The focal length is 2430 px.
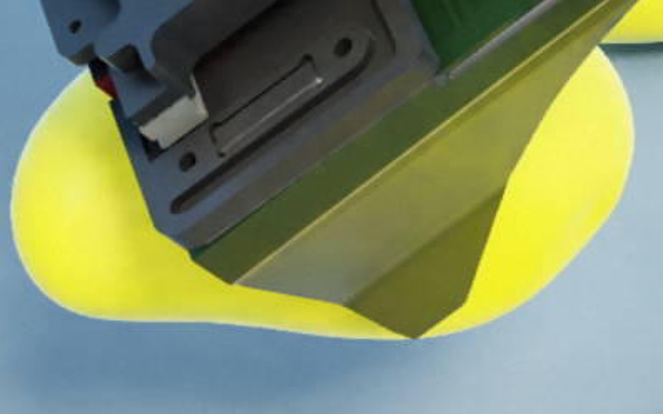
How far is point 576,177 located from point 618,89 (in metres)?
0.024

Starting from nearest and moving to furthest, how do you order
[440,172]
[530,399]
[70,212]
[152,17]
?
1. [152,17]
2. [440,172]
3. [70,212]
4. [530,399]

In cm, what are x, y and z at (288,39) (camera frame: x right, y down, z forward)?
(-0.7, -2.6, 37.1)

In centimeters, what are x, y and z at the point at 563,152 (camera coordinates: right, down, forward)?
(4.2, -1.0, 43.6)

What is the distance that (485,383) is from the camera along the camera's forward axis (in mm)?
588

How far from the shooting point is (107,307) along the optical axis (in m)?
0.428

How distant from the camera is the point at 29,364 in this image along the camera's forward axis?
0.585m

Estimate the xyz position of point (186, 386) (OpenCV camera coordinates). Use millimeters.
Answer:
(-35, 43, 584)

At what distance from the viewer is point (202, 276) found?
42.7cm

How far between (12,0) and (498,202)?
263 mm

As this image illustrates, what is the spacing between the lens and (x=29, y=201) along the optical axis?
16.77 inches

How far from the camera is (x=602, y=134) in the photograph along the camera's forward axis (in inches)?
17.51

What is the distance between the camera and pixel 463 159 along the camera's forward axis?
385mm

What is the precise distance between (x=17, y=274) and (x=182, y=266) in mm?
181

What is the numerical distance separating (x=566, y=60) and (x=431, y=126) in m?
0.024

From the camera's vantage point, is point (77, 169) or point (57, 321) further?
point (57, 321)

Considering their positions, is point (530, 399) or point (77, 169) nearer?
point (77, 169)

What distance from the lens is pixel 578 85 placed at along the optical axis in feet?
1.451

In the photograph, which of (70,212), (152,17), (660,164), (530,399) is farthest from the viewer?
(660,164)

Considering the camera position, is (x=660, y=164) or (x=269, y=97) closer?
(x=269, y=97)

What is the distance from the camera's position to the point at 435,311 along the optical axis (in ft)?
1.422

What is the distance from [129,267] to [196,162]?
0.193 ft

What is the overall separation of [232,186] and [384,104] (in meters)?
0.026
